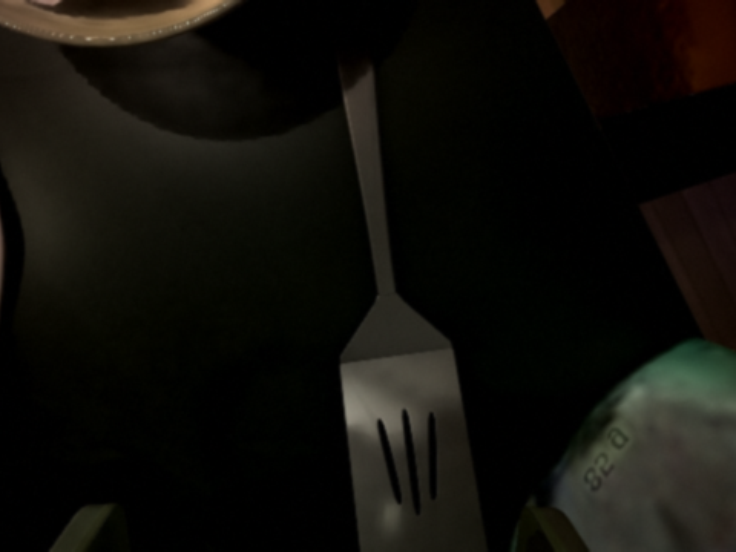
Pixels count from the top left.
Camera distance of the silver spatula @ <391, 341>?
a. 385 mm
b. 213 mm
b
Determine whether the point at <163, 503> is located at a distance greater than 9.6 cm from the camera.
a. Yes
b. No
a
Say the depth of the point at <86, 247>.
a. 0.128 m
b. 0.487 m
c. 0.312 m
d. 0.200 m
d
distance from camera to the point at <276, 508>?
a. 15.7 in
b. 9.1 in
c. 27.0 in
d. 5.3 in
b
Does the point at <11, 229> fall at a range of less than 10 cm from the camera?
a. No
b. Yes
a
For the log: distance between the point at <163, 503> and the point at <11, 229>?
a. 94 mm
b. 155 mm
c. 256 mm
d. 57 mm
b
